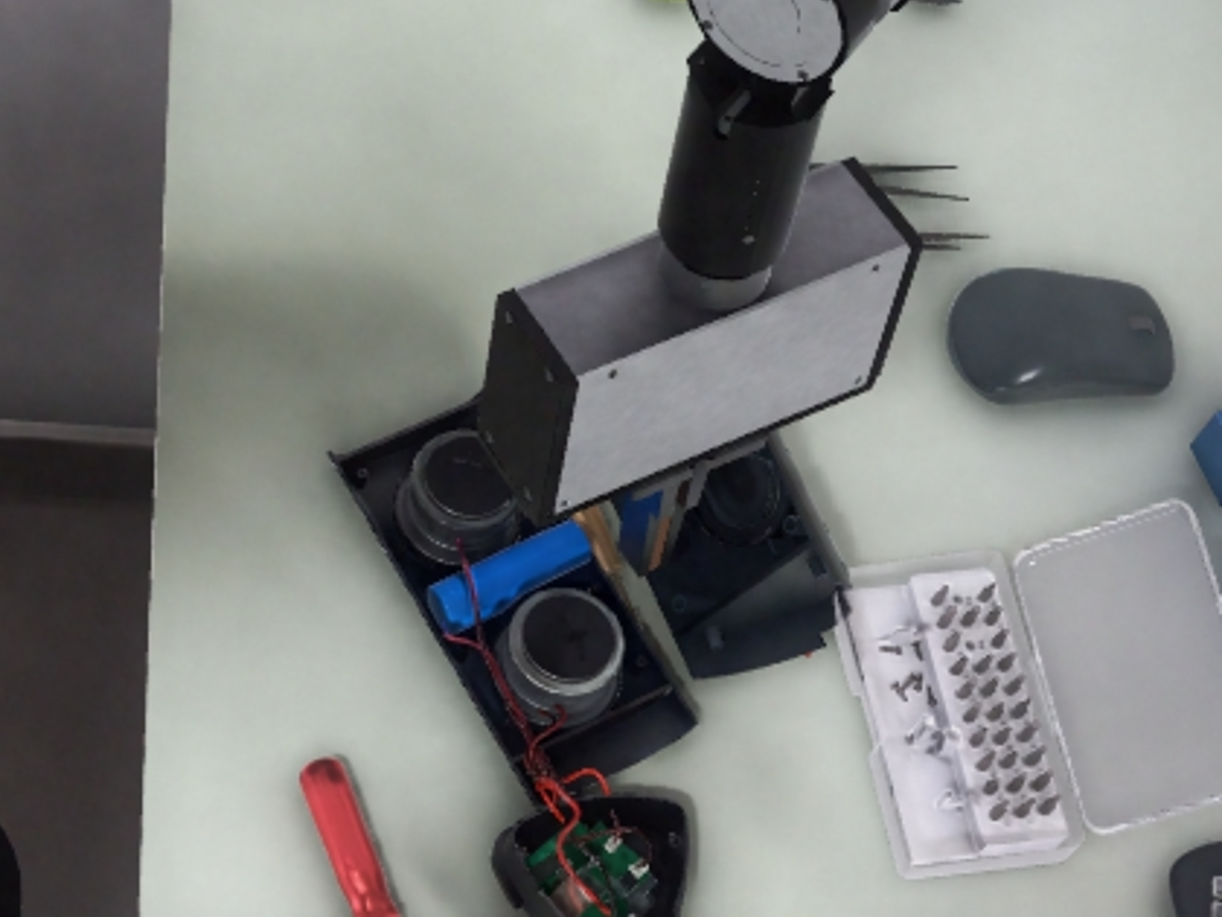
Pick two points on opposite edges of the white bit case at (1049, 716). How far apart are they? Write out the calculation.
Actual size ≈ 11.8 cm
Endpoints: (1015, 555), (1078, 846)
Size in the image = √((1078 - 1015)² + (846 - 555)²) = 298 px
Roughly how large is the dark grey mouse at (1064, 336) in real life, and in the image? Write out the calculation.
Actual size ≈ 9.5 cm
Endpoints: (946, 336), (1172, 336)
Size in the image = 1172 - 946 = 226 px
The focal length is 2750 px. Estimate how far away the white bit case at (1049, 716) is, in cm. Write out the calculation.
Distance = focal length × actual size / size in the image = 2750 × 11.8 / 298 = 108.9 cm
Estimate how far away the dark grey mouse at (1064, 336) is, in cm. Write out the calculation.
Distance = focal length × actual size / size in the image = 2750 × 9.5 / 226 = 115.6 cm
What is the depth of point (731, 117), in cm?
85.2
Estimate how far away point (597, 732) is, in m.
1.05
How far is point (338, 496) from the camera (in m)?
1.10
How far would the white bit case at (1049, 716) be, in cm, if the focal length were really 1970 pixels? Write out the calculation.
Distance = focal length × actual size / size in the image = 1970 × 11.8 / 298 = 78.0 cm
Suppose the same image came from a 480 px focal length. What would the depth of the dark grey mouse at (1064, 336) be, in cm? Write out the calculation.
Distance = focal length × actual size / size in the image = 480 × 9.5 / 226 = 20.2 cm
